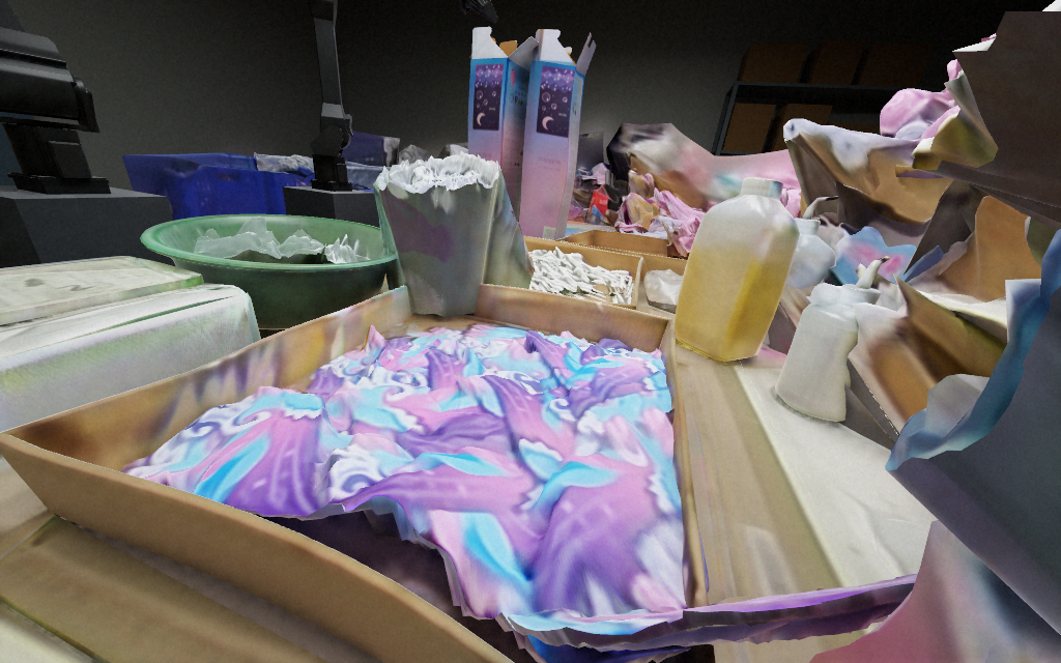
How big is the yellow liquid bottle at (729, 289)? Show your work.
Physical size ≈ 19.3 cm
Edge pixels: (708, 356), (761, 195)
Apparent size = √((761 − 708)² + (356 − 195)²) = 169 px
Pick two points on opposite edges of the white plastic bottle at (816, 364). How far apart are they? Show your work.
Physical size ≈ 11.2 cm
Edge pixels: (808, 414), (827, 302)
Apparent size = √((827 − 808)² + (414 − 302)²) = 114 px
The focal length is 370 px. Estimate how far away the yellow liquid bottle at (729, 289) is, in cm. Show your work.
Depth = focal length × physical size / apparent size = 370 × 19.3 / 169 = 42.3 cm
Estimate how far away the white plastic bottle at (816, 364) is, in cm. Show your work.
Depth = focal length × physical size / apparent size = 370 × 11.2 / 114 = 36.4 cm
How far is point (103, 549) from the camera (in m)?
0.184
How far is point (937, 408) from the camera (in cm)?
8.2
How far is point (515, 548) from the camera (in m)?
0.171
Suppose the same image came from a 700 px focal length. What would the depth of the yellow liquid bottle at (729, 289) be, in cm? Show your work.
Depth = focal length × physical size / apparent size = 700 × 19.3 / 169 = 79.9 cm
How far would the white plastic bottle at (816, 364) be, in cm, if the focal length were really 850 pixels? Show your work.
Depth = focal length × physical size / apparent size = 850 × 11.2 / 114 = 83.5 cm
